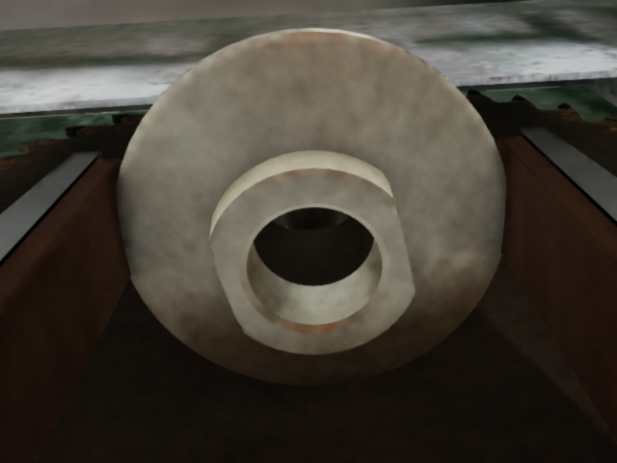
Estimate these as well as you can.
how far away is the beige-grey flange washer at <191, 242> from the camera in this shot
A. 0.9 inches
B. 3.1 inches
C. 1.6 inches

B.

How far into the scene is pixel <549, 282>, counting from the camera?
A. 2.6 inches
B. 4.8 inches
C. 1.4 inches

A.

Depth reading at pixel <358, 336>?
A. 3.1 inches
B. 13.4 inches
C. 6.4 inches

A.

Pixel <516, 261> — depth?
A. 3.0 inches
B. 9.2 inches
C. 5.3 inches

A.

